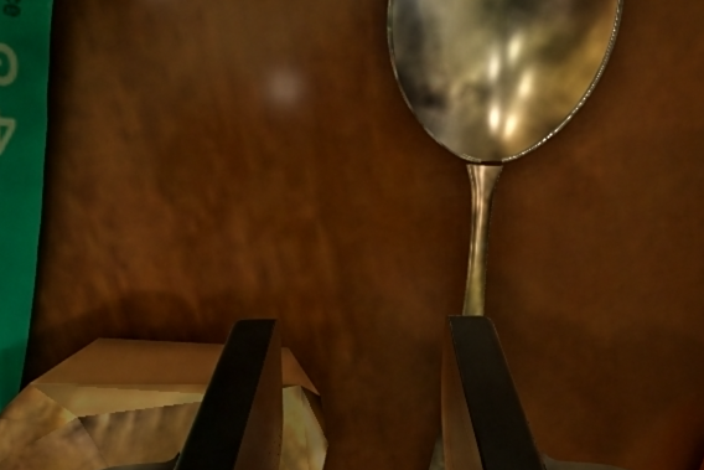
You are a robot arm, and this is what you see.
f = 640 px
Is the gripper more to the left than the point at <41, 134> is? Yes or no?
no
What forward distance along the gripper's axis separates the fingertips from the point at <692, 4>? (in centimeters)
5.7 cm
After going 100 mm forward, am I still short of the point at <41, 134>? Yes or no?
no
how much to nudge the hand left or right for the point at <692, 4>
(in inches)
2.7 in right
